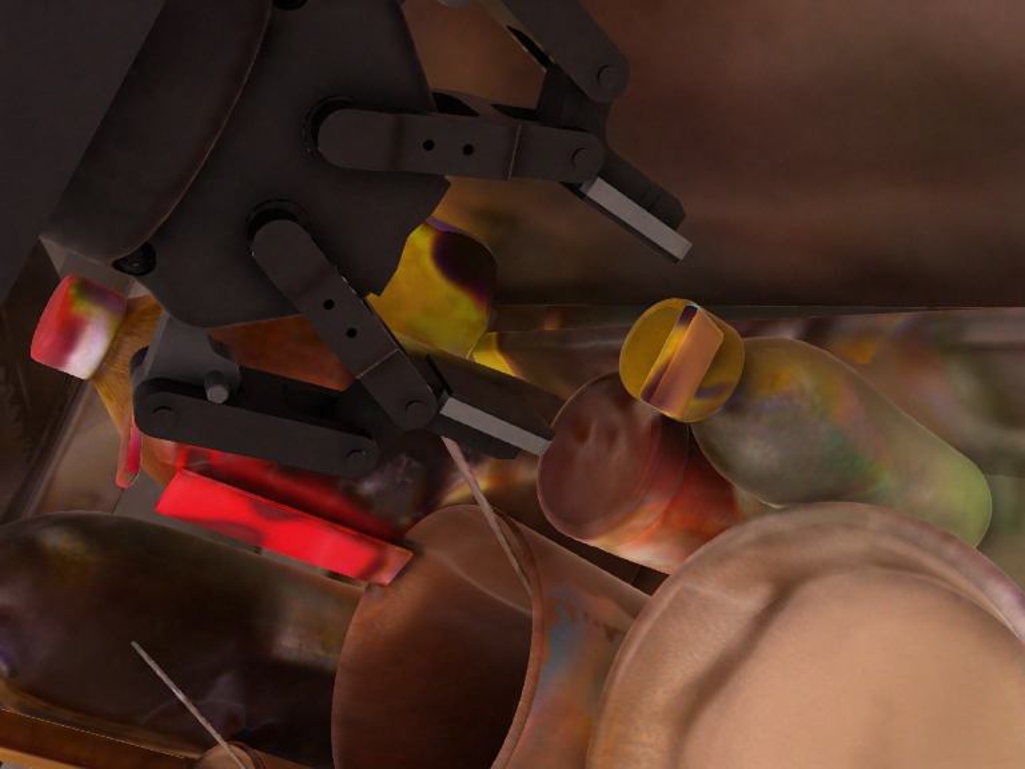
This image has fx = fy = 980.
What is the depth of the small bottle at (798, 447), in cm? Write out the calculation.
True span: about 5.0 cm
Opposite edges: (770, 505), (842, 361)
Apparent span = sqrt((842 - 770)^2 + (505 - 361)^2) = 161 px
Depth = focal length * true span / apparent span = 980 * 5.0 / 161 = 30.4 cm
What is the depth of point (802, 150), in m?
0.34
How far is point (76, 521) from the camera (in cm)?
45.6
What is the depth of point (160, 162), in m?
0.17
